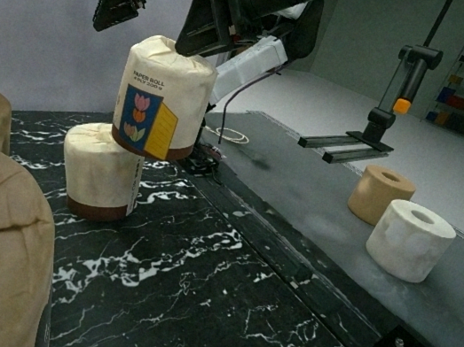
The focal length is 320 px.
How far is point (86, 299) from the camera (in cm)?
36.4
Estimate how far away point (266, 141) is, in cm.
99.8
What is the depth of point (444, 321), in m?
0.490
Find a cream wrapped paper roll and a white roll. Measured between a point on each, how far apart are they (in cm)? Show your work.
Cream wrapped paper roll: at (172, 99), depth ≈ 35.7 cm
White roll: at (408, 248), depth ≈ 53.8 cm
Gap across the image ≈ 43.4 cm
Depth gap = 53.8 − 35.7 = 18.1 cm
Total distance = √(gap across the image² + depth gap²) = √(43.4² + 18.1²) = 47.0 cm
